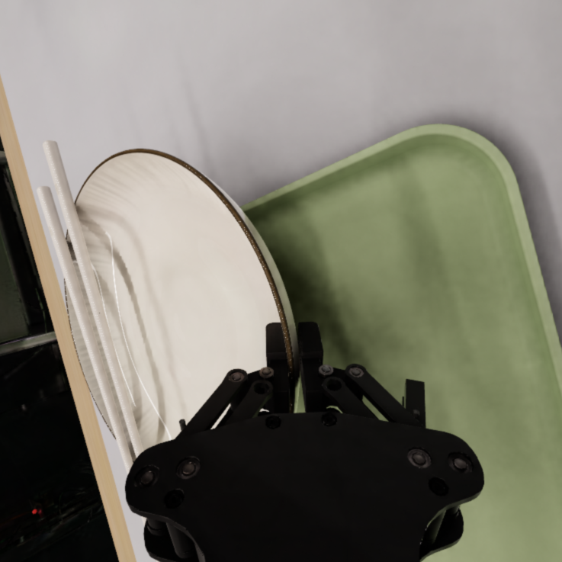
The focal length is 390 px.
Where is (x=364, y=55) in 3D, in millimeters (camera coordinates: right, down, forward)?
(39, -106, 184)

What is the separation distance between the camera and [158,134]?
11.20 inches

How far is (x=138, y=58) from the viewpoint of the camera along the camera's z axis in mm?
283

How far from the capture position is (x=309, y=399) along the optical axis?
0.133m

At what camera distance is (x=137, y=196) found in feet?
0.704

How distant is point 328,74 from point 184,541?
20.1 cm

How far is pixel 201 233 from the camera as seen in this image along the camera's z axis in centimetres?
19.6

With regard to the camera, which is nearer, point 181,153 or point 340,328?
point 340,328

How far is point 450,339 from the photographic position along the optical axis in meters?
0.180

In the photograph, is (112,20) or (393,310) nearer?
(393,310)

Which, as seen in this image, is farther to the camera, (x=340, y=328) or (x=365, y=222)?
(x=340, y=328)

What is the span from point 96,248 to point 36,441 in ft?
5.930

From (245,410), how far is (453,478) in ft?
0.196

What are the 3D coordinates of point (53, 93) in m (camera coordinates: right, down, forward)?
(-0.210, -0.174, 0.366)

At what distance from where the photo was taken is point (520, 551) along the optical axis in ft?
0.582

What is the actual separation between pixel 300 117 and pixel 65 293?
180mm

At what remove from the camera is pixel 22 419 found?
1.533 m
